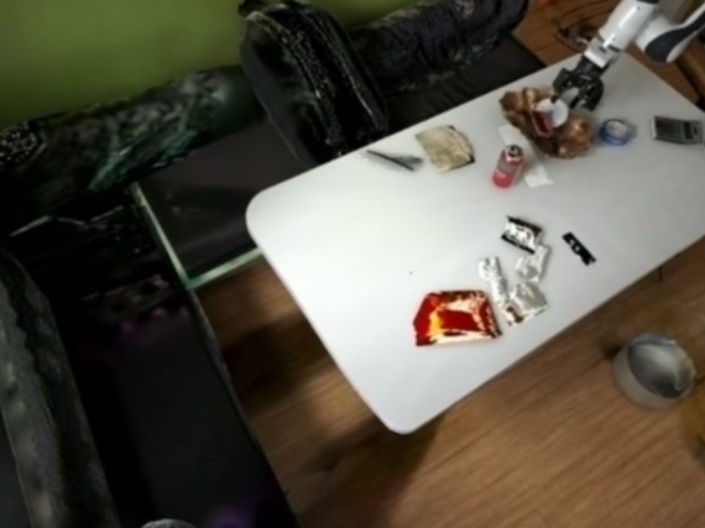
- At what distance from the camera does the black backpack located at 329,92 appear? No need to be exact.
- 1.7 meters
- Estimate depth: the brown wavy-edged dish located at 565,140. No need to be exact.
- 1.7 meters
- What's the depth of the dark bolster cushion located at 408,38 in this frame? No need to be exact.
- 2.1 meters
- How much distance lies between the brown wavy-edged dish located at 565,140 and the red soda can located at 513,157, point to point? No need to be exact.
- 0.3 meters
- Judging from the image, how far is pixel 275,343 from pixel 599,99? No need to be exact.
- 1.4 meters
- How much further from the lens than pixel 78,479 is the round grey container located at 657,381? No need to be exact.
- 1.0 meters
- how far away is pixel 275,343 from the camera in this shot
No need to be exact.
- 2.1 meters
